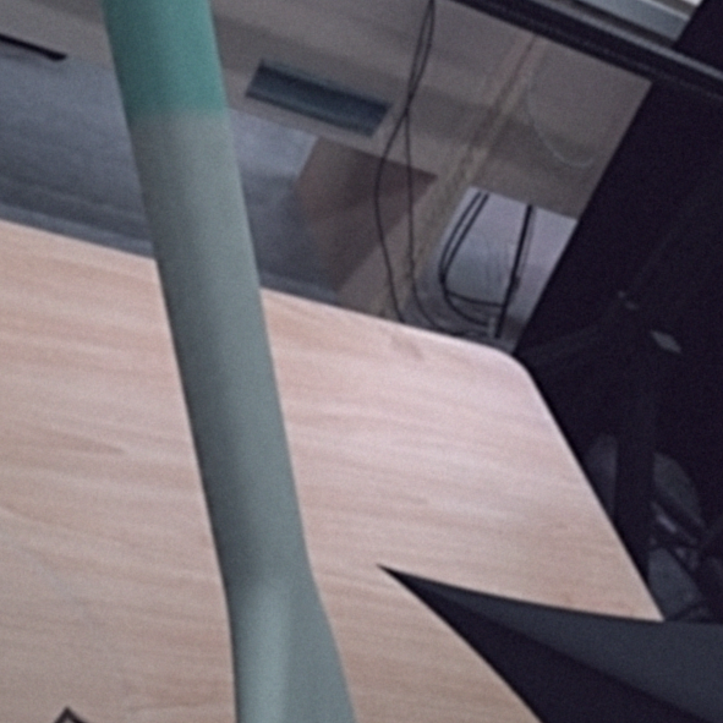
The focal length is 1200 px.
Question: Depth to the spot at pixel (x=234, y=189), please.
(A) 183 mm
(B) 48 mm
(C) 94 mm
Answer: C

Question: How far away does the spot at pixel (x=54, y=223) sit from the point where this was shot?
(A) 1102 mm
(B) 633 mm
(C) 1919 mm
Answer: C

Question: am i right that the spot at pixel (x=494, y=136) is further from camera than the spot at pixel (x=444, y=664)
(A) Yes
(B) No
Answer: A

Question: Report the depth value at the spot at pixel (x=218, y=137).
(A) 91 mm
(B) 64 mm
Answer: A

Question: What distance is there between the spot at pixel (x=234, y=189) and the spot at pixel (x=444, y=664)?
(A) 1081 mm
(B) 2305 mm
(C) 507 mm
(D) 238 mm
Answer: C

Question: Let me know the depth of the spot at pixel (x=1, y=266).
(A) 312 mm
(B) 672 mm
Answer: B

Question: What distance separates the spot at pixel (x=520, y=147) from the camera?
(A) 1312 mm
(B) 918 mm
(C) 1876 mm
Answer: C

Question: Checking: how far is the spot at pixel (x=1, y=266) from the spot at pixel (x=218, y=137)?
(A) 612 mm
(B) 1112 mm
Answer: A

